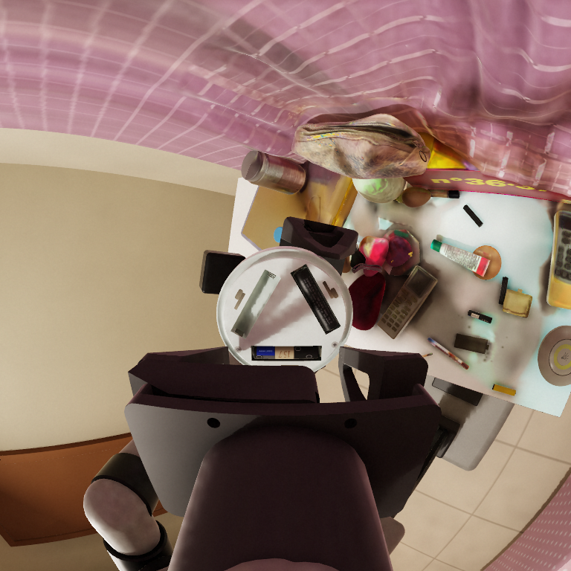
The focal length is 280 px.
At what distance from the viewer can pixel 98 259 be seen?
3.824 feet

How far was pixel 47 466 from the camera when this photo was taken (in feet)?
3.228

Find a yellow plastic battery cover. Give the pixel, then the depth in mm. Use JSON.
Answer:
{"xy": [514, 305], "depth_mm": 339}

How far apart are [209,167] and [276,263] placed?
953 mm

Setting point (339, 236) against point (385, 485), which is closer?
point (385, 485)

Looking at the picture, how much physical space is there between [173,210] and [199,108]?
1.160m

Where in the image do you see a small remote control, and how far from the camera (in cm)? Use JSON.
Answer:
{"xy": [421, 288], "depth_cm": 44.5}

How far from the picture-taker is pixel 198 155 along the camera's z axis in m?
0.560

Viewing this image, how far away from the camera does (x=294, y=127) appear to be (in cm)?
43.2

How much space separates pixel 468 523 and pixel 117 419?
202.8 cm

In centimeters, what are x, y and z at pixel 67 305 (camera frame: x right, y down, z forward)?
(-105.5, 9.5, 108.2)

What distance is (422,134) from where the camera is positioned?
0.344 m

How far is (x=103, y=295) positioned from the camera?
1216 mm

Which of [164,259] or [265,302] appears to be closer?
[265,302]

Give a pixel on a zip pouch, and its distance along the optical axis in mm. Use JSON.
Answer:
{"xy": [372, 135], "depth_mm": 297}

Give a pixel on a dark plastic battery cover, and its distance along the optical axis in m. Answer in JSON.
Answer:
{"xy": [465, 343], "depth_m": 0.399}

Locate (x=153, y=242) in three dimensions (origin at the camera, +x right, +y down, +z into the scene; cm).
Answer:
(-69.1, -22.8, 135.9)

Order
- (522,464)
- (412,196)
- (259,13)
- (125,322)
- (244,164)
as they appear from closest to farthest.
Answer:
(259,13)
(412,196)
(244,164)
(522,464)
(125,322)

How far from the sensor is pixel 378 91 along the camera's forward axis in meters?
0.266

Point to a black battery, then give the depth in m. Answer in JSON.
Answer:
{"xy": [311, 353], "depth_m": 0.184}

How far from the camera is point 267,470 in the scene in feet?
0.190

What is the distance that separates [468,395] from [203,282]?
990 mm
